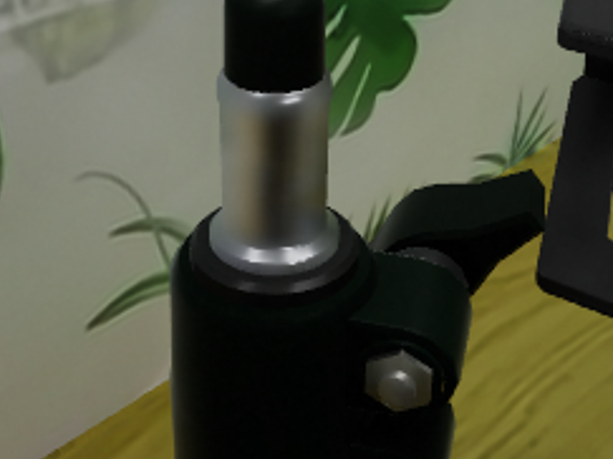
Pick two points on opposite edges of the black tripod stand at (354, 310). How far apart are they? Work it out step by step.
Physical size ≈ 3.7 cm
Edge pixels: (169, 273), (469, 334)
Size in the image = √((469 − 169)² + (334 − 273)²) = 306 px
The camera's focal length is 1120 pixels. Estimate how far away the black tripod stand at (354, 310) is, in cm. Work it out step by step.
Depth = focal length × physical size / size in the image = 1120 × 3.7 / 306 = 13.5 cm
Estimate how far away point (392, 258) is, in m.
0.14
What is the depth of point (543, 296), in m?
0.60
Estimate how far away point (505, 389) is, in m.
0.54
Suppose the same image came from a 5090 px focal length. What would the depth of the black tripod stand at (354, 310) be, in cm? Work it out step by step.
Depth = focal length × physical size / size in the image = 5090 × 3.7 / 306 = 61.5 cm
